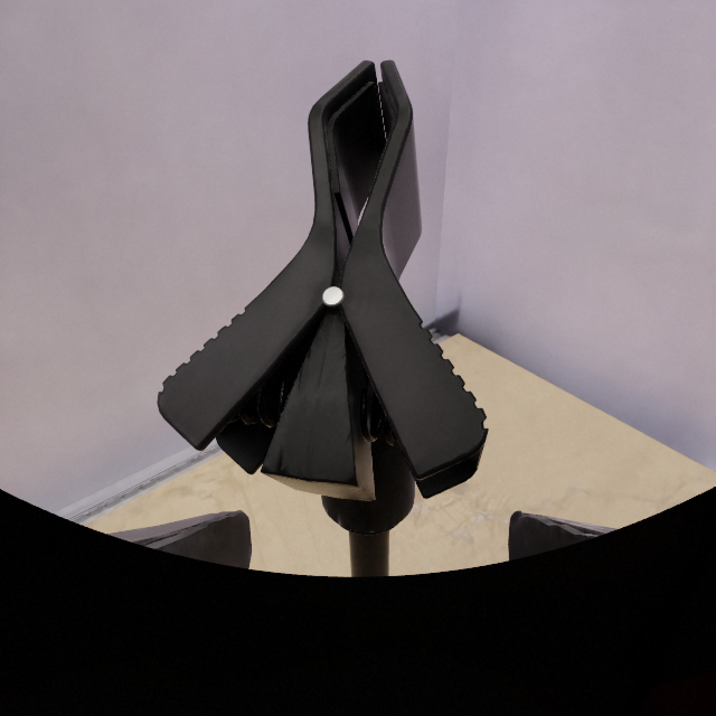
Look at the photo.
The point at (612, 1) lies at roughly 41.4 centimetres from the camera.
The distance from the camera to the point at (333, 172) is 9.8 centimetres.
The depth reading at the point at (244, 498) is 45.9 centimetres.
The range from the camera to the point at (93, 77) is 35.1 centimetres.
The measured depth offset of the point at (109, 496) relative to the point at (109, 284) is 6.9 centimetres.
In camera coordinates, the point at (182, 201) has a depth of 42.4 centimetres.
